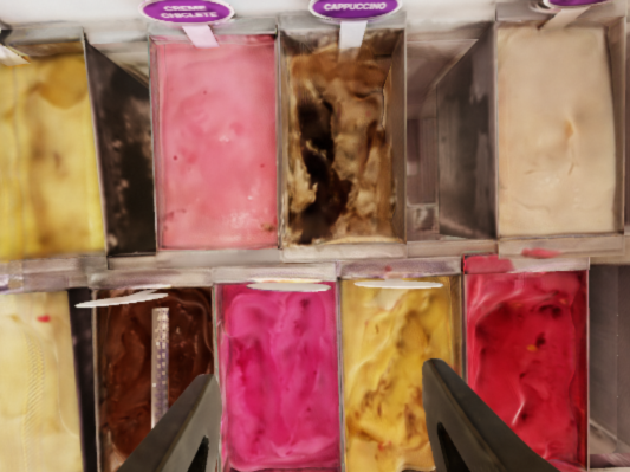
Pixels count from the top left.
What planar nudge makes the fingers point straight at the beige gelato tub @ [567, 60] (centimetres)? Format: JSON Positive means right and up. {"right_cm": 23.6, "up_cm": 6.3}
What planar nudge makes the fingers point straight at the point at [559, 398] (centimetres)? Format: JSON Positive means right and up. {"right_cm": 25.9, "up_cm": -24.3}
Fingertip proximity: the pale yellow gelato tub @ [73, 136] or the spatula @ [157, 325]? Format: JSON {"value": "spatula"}
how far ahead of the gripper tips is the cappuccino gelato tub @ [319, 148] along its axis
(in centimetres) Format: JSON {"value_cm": 40.0}
